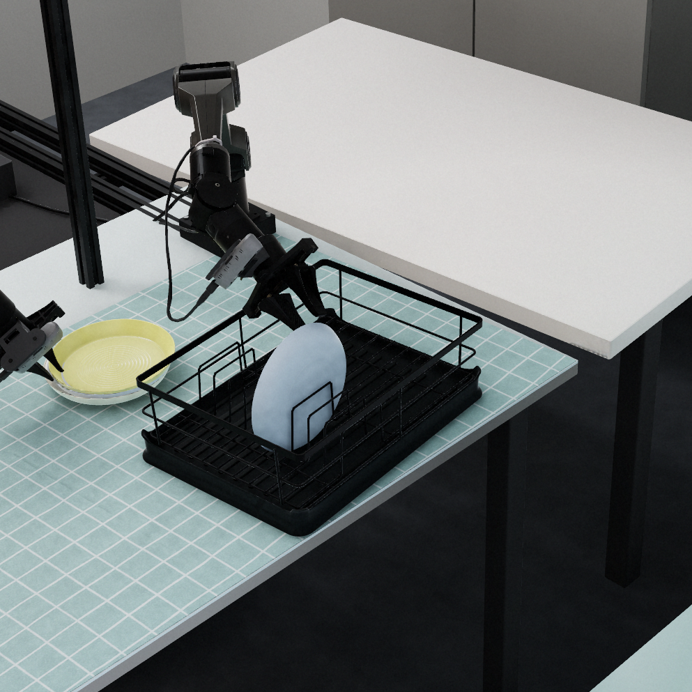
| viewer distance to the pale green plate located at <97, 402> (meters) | 2.36 |
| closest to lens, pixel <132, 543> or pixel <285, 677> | pixel <132, 543> |
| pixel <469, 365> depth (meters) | 2.44 |
